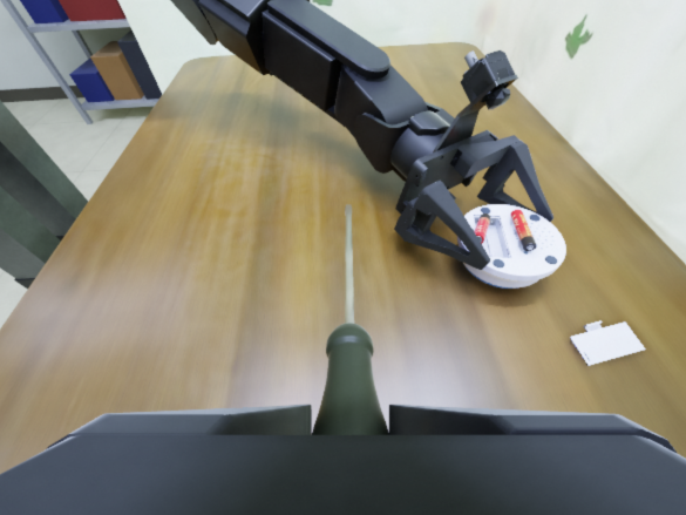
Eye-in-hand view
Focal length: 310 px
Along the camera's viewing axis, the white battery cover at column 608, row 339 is 10 in out.
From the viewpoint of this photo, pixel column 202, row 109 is 21 in away.
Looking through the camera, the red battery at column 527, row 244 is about 10 in away.
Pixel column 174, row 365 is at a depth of 10 in.
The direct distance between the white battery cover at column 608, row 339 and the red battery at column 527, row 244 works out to 4 in.
